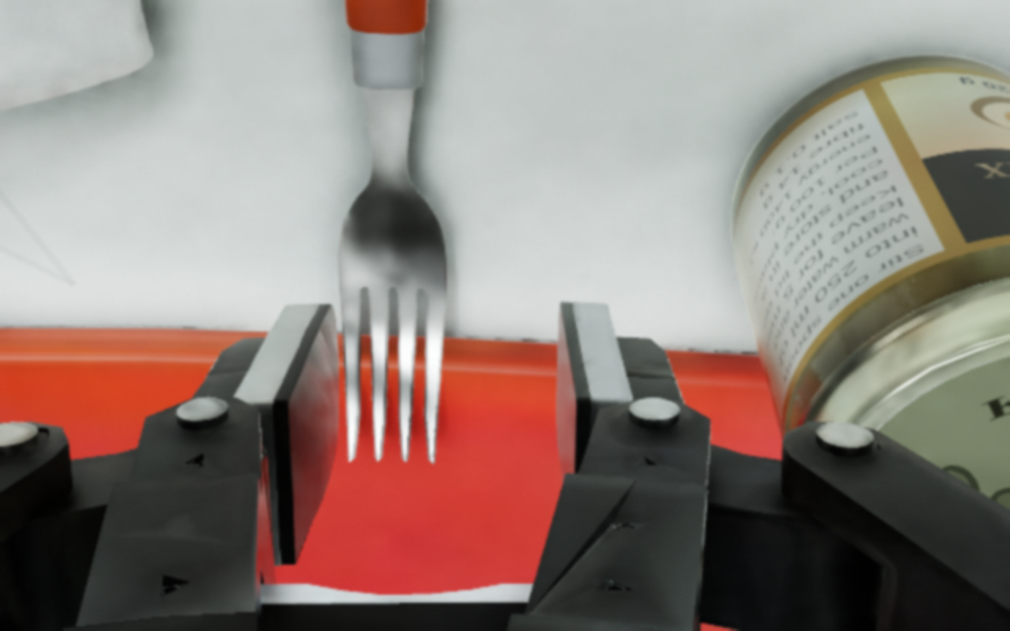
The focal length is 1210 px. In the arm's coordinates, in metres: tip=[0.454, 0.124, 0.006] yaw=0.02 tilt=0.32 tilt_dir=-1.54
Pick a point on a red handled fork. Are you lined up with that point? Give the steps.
Red handled fork: pixel (377, 246)
Where the gripper would land: (465, 67)
Gap right in the picture ≈ -0.020 m
Gap up in the picture ≈ -0.041 m
Picture right, in the arm's axes = (cos(yaw), sin(yaw)) = (cos(0.02), sin(0.02)) = (1.000, 0.020)
Picture up, in the arm's axes = (-sin(yaw), cos(yaw)) = (-0.020, 1.000)
Move = gap right · picture right + gap up · picture up = -0.020 · (1.000, 0.020) + (-0.041) · (-0.020, 1.000) = (-0.019, -0.041) m
New position = tip + move = (0.454, 0.124) + (-0.019, -0.041) = (0.435, 0.083) m
Distance to move = √((-0.019)² + (-0.041)²) = 0.045 m
Lined up (within 0.02 m)? 0.045 ≥ 0.02, so no
